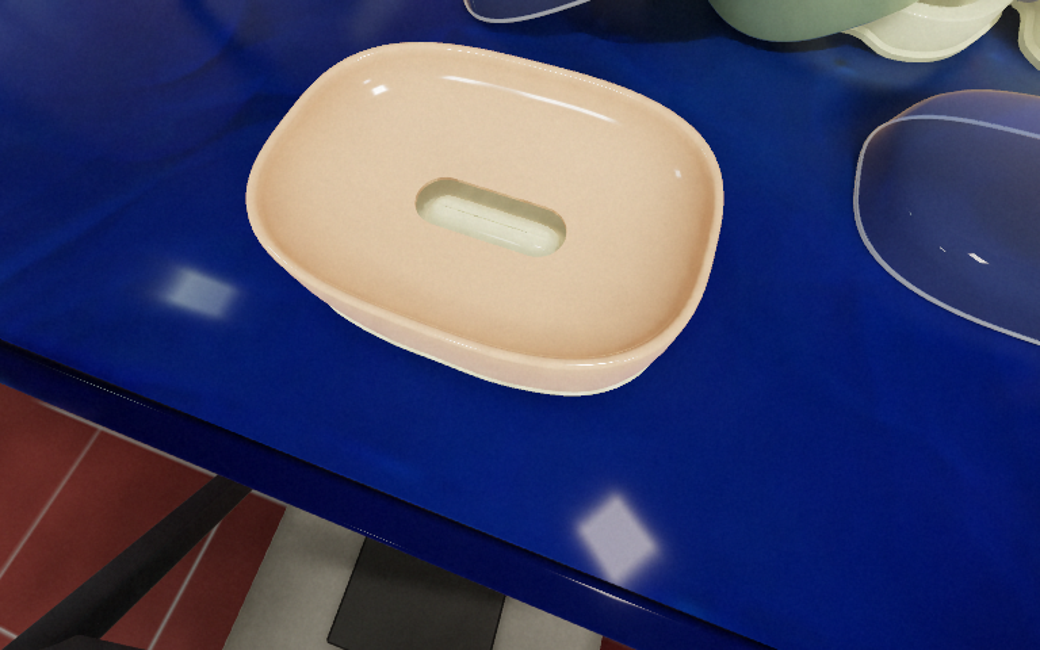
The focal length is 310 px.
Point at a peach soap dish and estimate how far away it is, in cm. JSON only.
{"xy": [642, 169], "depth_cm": 10.1}
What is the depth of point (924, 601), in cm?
8.5
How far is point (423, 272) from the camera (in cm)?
9.5
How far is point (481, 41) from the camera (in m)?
0.15
